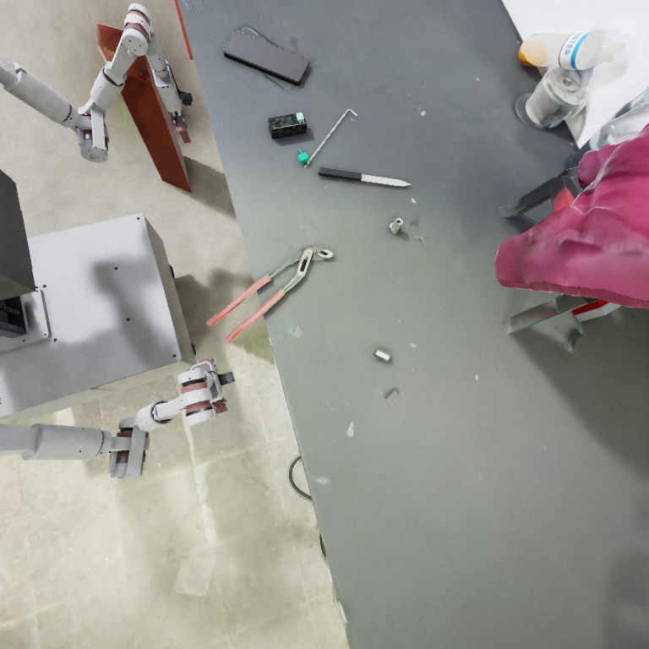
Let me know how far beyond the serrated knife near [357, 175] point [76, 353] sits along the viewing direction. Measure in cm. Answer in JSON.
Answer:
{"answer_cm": 35}
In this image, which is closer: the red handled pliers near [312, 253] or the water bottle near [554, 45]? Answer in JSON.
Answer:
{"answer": "red handled pliers"}
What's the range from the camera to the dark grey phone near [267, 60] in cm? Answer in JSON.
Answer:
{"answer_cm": 72}
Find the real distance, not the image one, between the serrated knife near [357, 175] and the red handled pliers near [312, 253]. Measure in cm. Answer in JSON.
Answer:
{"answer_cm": 20}
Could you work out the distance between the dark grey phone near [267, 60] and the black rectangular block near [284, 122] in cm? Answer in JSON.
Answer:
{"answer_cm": 18}
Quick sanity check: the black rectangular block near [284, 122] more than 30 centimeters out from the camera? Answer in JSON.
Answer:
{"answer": true}
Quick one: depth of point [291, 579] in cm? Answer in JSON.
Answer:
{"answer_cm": 130}
